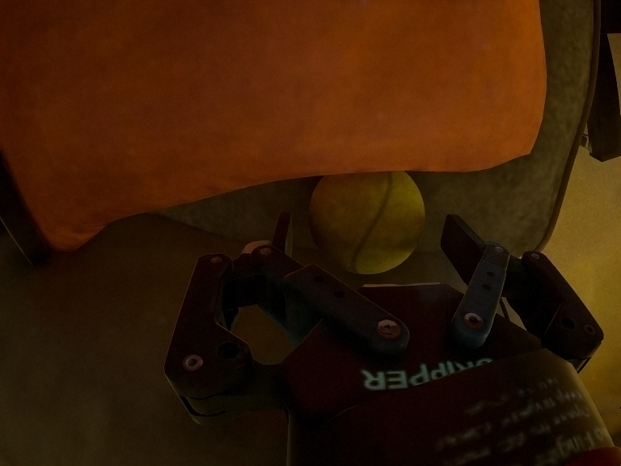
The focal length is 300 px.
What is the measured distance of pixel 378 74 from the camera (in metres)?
0.061

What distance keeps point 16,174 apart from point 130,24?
10.7 centimetres

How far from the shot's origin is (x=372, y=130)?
0.073 m

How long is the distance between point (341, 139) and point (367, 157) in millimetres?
12

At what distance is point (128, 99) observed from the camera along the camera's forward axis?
60mm

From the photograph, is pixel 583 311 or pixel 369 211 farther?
pixel 369 211

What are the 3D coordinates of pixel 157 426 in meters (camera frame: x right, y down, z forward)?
(-0.070, 0.088, 0.102)

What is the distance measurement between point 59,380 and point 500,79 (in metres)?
0.239

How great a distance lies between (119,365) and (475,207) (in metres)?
0.228

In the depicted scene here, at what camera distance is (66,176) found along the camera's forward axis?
8.0cm

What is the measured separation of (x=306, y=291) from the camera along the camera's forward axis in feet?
0.283

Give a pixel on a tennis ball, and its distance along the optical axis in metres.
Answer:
(377,226), 0.131 metres

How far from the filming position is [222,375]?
0.064 m

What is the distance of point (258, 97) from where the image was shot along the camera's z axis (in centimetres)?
6.1

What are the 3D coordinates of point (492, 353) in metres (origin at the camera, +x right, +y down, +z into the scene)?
(0.051, 0.034, 0.067)

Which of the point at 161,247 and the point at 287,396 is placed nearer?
the point at 287,396

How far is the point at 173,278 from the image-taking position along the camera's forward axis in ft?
0.631

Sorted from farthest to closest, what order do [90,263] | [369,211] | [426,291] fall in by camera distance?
[90,263] → [369,211] → [426,291]
